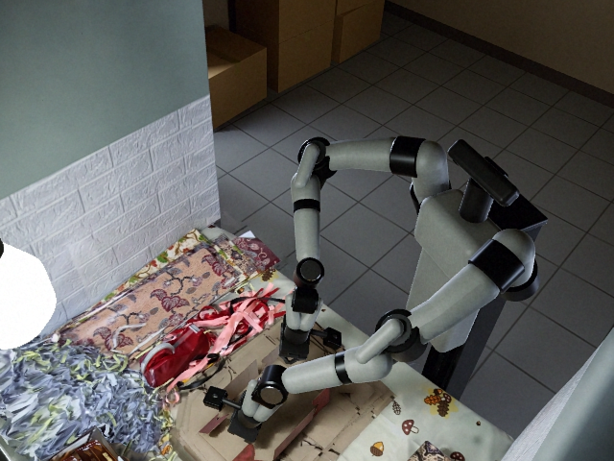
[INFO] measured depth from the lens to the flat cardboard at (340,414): 4.7 ft
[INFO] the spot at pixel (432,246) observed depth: 4.2 ft
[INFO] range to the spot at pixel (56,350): 4.8 ft
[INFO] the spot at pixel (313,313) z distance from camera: 4.3 ft
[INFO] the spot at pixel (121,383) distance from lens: 4.6 ft
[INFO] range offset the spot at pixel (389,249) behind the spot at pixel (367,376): 5.9 ft
